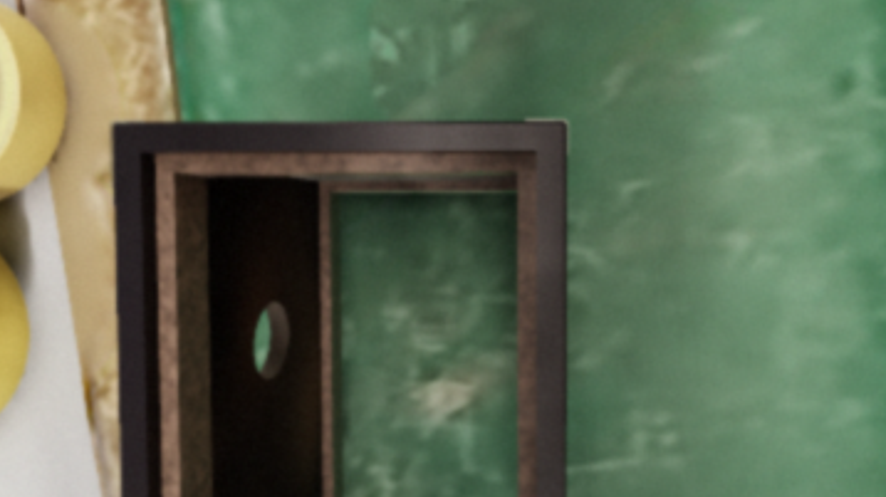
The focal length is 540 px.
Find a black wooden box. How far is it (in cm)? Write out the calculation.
Position in the image: (199, 431)
Opposite edges: (118, 421), (566, 421)
Size in pixels = 566 − 118 = 448 px
Physical size ≈ 10.8 cm
Depth = focal length × physical size ÷ size in pixels = 540 × 10.8 ÷ 448 = 13.0 cm
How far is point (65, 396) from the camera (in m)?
0.256
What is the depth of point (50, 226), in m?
0.254
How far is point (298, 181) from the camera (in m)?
0.219
